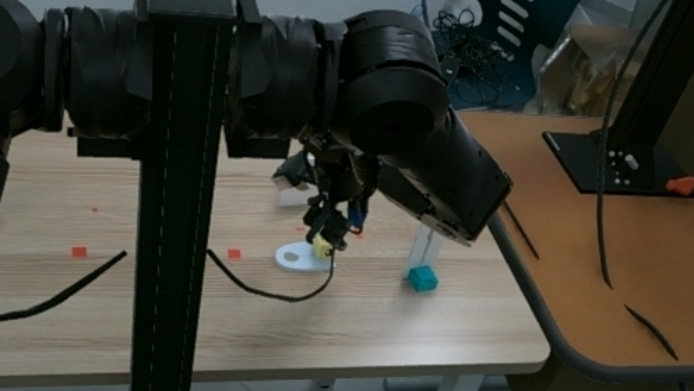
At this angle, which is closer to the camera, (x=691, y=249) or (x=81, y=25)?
(x=81, y=25)

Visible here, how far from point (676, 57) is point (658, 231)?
0.972 feet

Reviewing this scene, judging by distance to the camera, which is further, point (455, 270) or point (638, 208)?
point (638, 208)

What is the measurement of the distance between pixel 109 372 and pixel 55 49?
526 mm

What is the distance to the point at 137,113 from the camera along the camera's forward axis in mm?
559

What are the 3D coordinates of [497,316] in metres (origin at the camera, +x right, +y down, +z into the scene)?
(0.215, 0.173, 1.163)

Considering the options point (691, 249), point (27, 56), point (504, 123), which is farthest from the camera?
point (504, 123)

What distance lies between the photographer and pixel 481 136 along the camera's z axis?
152.7cm

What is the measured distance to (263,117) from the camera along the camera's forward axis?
1.927 ft

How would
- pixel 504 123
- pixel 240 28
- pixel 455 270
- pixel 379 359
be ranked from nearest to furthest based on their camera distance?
1. pixel 240 28
2. pixel 379 359
3. pixel 455 270
4. pixel 504 123

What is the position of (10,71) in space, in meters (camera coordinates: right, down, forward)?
(-0.227, -0.083, 0.517)

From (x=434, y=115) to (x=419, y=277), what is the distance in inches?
22.47

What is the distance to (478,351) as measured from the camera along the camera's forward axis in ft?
3.614

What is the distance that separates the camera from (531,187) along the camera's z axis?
1.424 meters

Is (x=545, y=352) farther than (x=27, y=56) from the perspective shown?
Yes

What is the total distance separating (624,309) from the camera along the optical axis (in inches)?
48.06

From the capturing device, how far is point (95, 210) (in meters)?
1.158

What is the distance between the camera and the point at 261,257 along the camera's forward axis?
3.786 ft

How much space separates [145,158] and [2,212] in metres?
0.612

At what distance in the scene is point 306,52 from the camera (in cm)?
58.1

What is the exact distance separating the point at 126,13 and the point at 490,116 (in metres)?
1.123

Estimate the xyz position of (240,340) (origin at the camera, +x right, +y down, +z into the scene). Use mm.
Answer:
(-139, 187, 1027)

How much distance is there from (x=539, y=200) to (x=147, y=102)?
3.196 feet
